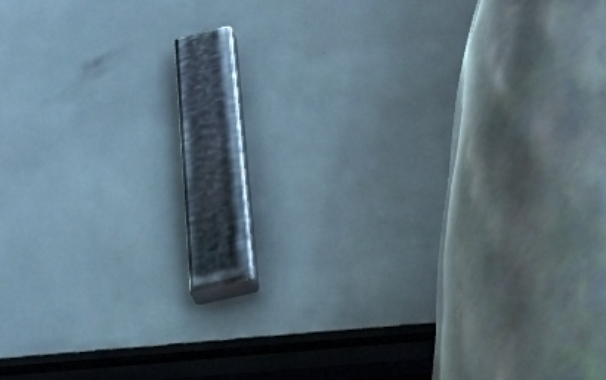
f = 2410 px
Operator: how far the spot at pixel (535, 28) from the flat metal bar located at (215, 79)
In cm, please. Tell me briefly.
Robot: I get 10.1cm.
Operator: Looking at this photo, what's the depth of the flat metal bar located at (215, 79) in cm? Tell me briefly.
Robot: The flat metal bar located at (215, 79) sits about 40.2cm away.
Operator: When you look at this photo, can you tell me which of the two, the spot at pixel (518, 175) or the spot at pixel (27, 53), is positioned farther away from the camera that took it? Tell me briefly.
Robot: The spot at pixel (27, 53) lies farther out.
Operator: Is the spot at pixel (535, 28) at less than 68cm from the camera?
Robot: yep
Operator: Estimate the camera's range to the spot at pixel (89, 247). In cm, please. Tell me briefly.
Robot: 38.9cm, roughly.
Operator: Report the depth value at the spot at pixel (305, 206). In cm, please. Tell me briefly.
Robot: Somewhere near 38.3cm.
